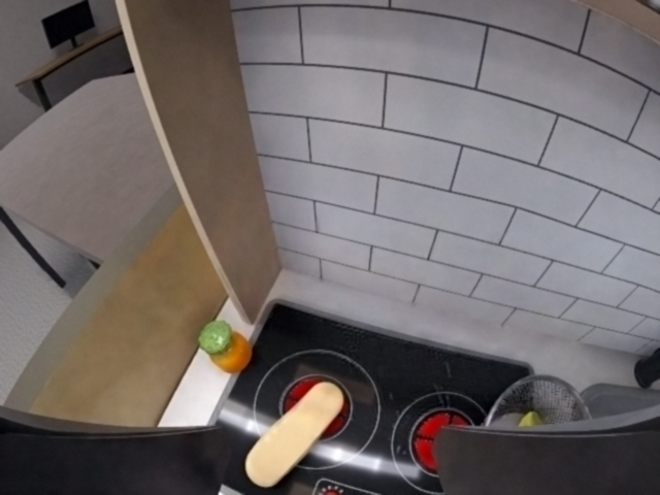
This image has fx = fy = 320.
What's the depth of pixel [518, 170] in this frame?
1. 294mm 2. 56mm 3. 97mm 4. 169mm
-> 4
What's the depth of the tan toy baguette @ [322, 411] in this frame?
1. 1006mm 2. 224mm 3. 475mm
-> 2
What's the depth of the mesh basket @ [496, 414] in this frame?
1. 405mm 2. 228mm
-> 2
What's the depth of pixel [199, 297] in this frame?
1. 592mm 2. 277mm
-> 2
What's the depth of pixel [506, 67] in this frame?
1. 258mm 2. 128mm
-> 2
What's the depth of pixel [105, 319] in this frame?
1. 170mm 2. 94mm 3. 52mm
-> 1
